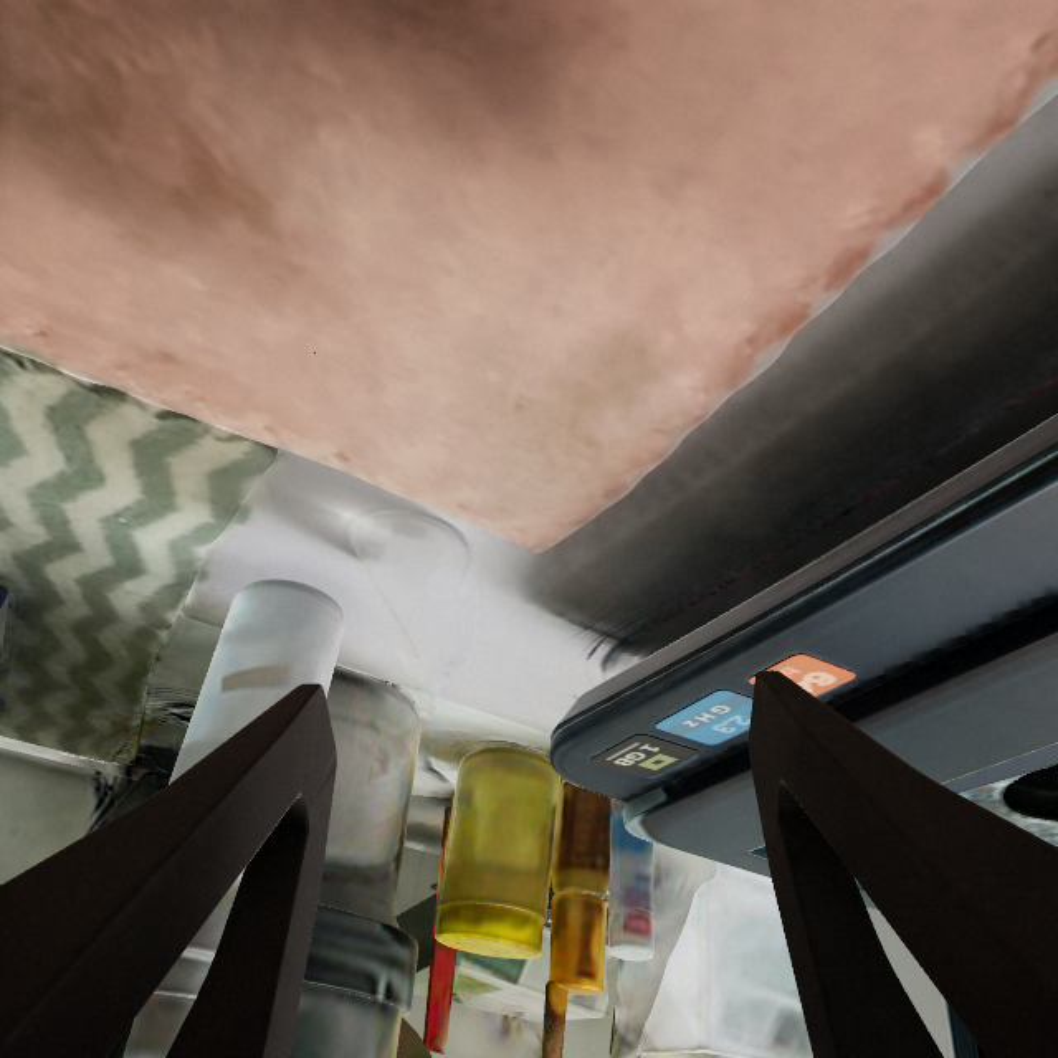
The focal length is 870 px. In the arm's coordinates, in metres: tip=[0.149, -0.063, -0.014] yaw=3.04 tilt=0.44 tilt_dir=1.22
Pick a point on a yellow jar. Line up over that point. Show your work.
Yellow jar: at (516, 809)
Where the gripper would land: (573, 376)
Gap right in the picture ~ -0.019 m
Gap up in the picture ~ -0.197 m
Picture right, in the arm's axes = (cos(yaw), sin(yaw)) = (cos(3.04), sin(3.04)) = (-0.995, 0.101)
Picture up, in the arm's axes = (-sin(yaw), cos(yaw)) = (-0.101, -0.995)
Move = gap right * picture right + gap up * picture up = -0.019 * (-0.995, 0.101) + (-0.197) * (-0.101, -0.995) = (0.039, 0.194) m
Target = tip + move = (0.149, -0.063) + (0.039, 0.194) = (0.188, 0.131) m
Length of the move = sqrt(0.039**2 + 0.194**2) = 0.198 m
Lined up before the move (within 0.02 m)? 0.198 >= 0.02, so no
